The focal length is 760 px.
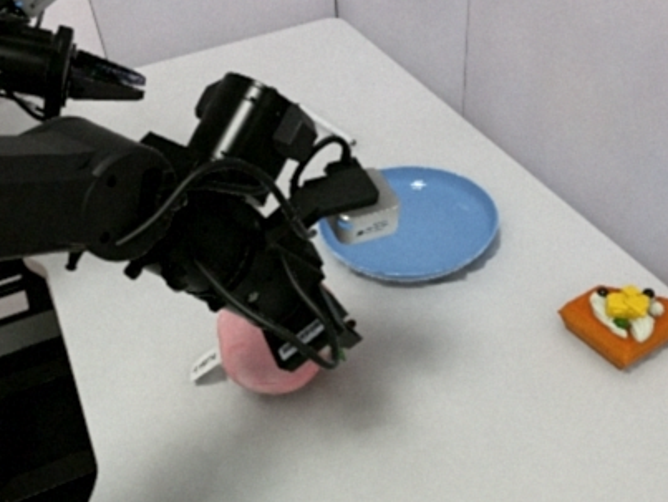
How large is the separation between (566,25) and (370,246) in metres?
0.305

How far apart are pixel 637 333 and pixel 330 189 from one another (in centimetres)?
35.4

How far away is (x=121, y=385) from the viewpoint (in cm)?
72.3

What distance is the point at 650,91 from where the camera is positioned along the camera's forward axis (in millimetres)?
724

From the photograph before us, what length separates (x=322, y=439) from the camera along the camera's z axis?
657 mm

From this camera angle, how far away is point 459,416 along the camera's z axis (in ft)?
2.186

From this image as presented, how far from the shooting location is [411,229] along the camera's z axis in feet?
2.859

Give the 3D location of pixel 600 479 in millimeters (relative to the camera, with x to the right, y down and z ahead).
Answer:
(216, 185, 608)

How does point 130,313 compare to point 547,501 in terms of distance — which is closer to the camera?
point 547,501

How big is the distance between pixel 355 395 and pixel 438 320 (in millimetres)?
125

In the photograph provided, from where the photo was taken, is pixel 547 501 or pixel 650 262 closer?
pixel 547 501

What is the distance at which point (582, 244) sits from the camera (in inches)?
32.86

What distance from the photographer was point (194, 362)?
0.740 m

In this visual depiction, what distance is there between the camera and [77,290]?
83.6cm

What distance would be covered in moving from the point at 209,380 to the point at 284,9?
0.789 metres

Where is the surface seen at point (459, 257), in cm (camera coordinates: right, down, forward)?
(13.6, 0.8, 82.6)

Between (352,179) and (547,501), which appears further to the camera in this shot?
(547,501)
